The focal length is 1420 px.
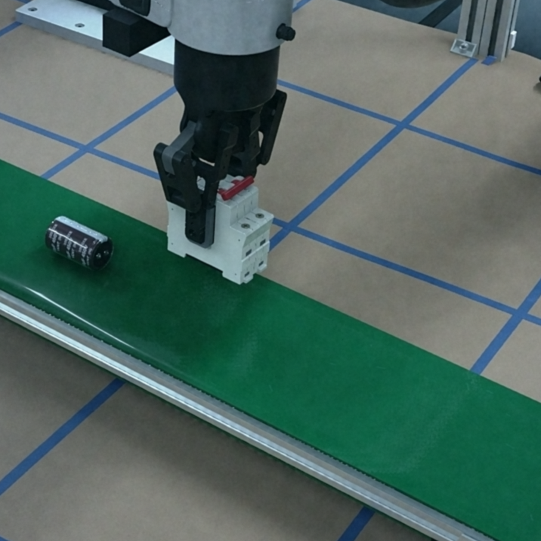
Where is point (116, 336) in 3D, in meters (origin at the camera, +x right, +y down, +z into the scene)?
(-0.121, 0.052, 1.111)

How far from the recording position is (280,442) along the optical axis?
103.7 centimetres

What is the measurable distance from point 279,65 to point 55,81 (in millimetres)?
261

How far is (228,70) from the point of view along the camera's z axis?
3.202 ft

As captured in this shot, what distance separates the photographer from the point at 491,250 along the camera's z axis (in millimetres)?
1371

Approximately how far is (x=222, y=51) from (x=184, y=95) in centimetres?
5.5

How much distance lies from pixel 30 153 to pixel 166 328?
0.41m

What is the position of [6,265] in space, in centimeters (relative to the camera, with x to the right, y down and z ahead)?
(-22.0, -0.4, 118.1)

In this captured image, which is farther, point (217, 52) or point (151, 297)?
point (151, 297)

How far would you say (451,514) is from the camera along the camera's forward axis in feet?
3.20

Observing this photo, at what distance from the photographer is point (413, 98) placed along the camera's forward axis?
5.284 ft

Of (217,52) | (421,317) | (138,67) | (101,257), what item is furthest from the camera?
(138,67)

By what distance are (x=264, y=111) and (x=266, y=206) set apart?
33.4cm

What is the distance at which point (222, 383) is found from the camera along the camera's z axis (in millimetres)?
1075

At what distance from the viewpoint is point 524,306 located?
4.265 feet

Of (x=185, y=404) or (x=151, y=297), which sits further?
(x=151, y=297)

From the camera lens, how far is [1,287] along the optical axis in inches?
45.29
